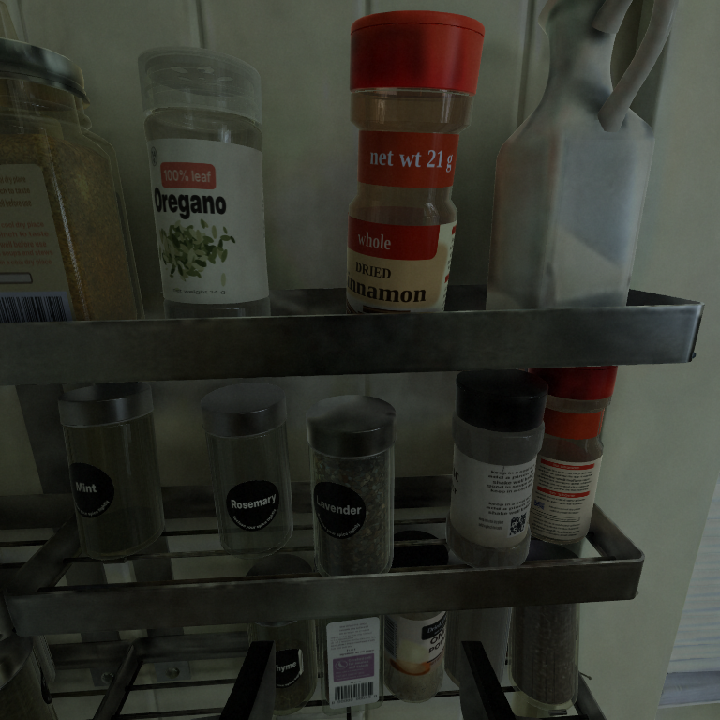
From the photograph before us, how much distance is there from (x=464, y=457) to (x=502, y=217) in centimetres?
11.7

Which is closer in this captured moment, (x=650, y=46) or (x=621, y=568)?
(x=650, y=46)

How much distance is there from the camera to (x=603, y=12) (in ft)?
0.469

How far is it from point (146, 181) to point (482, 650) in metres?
0.257

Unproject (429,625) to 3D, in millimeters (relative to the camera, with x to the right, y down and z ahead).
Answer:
(43, 164, 252)

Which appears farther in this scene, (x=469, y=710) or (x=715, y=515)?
(x=715, y=515)

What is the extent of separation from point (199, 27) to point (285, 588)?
0.915 feet

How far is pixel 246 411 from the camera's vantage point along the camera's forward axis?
201mm

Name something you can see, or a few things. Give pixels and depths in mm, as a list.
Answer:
- red lidded spice bottle (390, 271): 154 mm
- rosemary jar (254, 408): 204 mm
- black capped jar (487, 522): 208 mm
- white ceramic cruet (583, 144): 148 mm

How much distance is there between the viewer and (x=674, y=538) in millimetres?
280

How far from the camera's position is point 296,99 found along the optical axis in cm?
21.3

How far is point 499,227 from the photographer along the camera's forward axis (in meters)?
0.185

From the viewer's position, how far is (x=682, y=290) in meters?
0.231

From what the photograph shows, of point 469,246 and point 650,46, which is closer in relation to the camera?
point 650,46

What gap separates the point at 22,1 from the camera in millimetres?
195

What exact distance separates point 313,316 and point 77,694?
0.328 metres

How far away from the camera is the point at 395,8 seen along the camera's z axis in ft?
0.671

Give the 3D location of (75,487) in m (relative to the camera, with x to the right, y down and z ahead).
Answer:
(-0.150, 0.067, 0.215)
